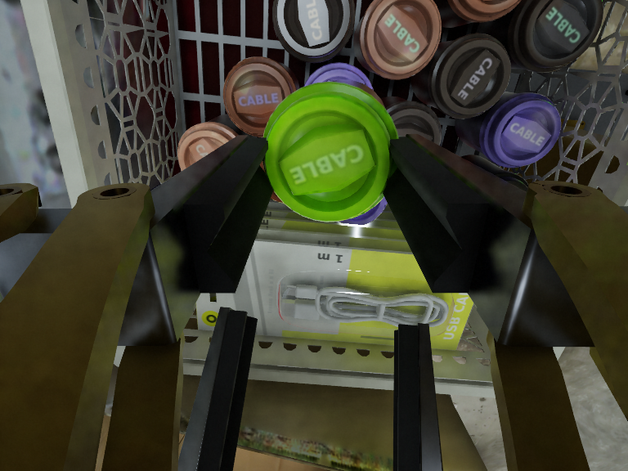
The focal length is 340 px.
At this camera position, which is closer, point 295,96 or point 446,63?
point 295,96

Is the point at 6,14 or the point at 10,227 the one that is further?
the point at 6,14

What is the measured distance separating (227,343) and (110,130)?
206 millimetres

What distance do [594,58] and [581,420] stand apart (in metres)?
1.457

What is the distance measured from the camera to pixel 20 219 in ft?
0.162

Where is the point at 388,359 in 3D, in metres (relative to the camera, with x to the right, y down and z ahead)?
(0.056, 0.094, 0.259)

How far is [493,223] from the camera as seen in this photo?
6.1 centimetres

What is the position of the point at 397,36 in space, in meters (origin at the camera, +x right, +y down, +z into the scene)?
(0.051, -0.122, 0.209)

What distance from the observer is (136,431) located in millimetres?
46

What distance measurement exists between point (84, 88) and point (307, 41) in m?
0.128

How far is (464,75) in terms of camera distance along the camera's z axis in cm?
21.8

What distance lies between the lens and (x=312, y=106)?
0.111 meters

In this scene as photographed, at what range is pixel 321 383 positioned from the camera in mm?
251

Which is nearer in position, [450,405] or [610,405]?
[450,405]

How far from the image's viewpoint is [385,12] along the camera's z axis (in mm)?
204

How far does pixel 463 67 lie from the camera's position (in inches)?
8.57

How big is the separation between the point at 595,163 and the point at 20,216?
0.840m
